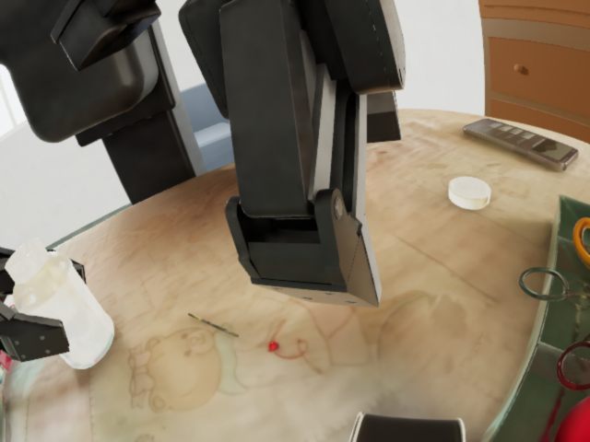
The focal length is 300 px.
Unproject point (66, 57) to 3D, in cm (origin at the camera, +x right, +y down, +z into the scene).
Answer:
(-25.7, -18.5, 22.8)

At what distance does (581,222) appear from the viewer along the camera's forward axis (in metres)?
0.136

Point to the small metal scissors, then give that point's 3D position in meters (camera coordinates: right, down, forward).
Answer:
(546, 270), at (0.146, 0.029, 0.128)

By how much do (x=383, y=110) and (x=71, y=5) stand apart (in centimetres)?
17.4

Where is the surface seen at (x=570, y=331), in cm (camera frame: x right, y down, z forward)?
(16.6, 6.7, 11.5)

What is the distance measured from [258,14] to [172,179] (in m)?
0.521

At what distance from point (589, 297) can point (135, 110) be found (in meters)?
0.552

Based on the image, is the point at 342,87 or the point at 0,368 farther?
the point at 0,368

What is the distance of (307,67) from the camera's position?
62 millimetres

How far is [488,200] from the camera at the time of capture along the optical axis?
23.0cm

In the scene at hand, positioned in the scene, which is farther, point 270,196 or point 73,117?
point 73,117

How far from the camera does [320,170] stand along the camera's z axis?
6.1 centimetres

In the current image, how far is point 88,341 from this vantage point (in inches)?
6.57

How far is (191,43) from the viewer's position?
7.0 cm

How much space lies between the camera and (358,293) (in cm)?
7.2

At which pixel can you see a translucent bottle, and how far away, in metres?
[31,263], 0.138 metres

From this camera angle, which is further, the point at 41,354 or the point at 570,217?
the point at 570,217

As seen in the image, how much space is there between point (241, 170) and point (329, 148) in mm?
21

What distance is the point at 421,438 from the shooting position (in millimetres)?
83

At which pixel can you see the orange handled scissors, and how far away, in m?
(575,239), 0.134 m
